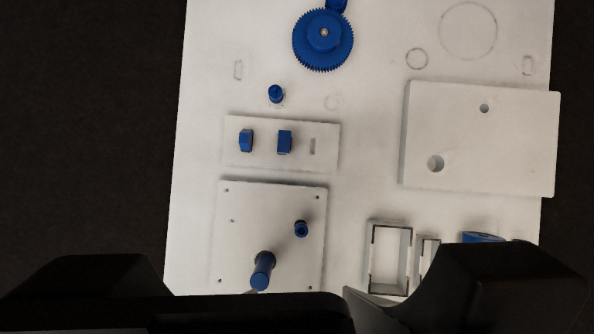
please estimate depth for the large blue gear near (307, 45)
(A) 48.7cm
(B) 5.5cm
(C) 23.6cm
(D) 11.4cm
(C)

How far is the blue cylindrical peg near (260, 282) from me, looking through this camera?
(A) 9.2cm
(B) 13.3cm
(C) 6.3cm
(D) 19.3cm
(D)

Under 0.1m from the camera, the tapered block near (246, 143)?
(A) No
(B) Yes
(A)

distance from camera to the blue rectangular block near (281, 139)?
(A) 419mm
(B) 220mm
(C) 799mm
(B)

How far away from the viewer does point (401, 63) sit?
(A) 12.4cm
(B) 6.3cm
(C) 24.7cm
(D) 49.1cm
(C)

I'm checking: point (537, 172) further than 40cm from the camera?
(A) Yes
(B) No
(B)

